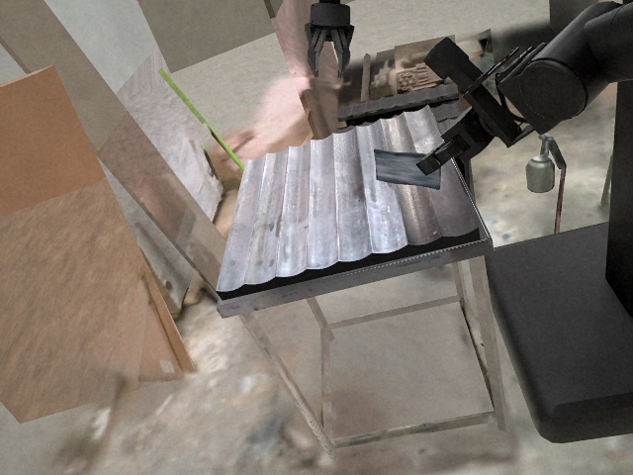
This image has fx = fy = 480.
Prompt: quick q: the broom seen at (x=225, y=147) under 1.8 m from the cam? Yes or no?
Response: no

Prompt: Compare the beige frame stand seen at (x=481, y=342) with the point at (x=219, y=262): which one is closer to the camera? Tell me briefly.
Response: The beige frame stand seen at (x=481, y=342), by the look of it.

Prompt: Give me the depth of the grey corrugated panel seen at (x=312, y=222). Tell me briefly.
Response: Maybe 0.97 m.

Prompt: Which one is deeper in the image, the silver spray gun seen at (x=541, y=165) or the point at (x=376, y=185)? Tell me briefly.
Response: The silver spray gun seen at (x=541, y=165) is further.

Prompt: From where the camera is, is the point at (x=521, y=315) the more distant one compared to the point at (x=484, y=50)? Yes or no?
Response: no

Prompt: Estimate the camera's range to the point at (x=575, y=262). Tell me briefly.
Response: The depth is 1.32 m.

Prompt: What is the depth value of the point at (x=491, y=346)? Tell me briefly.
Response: Close to 1.04 m.

